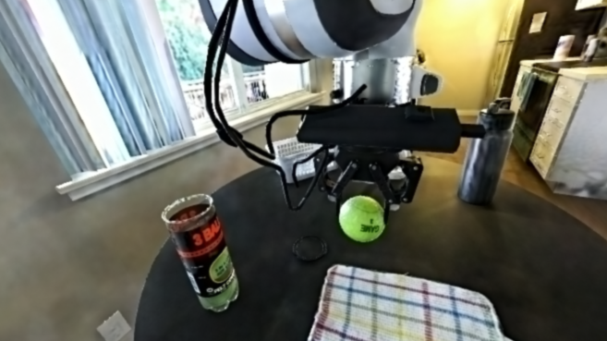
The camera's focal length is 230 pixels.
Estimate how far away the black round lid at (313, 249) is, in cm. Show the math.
True size ≈ 8.2 cm
Edges: (293, 249), (326, 249)
Size in pixels = 326 − 293 = 33 px
Distance from the camera = focal length × true size ÷ size in pixels = 230 × 8.2 ÷ 33 = 57.2 cm
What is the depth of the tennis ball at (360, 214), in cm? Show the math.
True size ≈ 6.7 cm
Edges: (358, 195), (364, 242)
Size in pixels = √((364 − 358)² + (242 − 195)²) = 47 px
Distance from the camera = focal length × true size ÷ size in pixels = 230 × 6.7 ÷ 47 = 32.8 cm
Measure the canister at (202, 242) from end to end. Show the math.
True size ≈ 20.9 cm
Edges: (182, 198), (229, 302)
Size in pixels = √((229 − 182)² + (302 − 198)²) = 114 px
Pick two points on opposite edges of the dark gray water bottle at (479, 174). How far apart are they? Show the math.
True size ≈ 21.1 cm
Edges: (470, 204), (493, 130)
Size in pixels = √((493 − 470)² + (204 − 130)²) = 77 px
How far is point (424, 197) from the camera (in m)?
0.694
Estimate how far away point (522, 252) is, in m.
0.481
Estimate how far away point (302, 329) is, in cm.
38.5
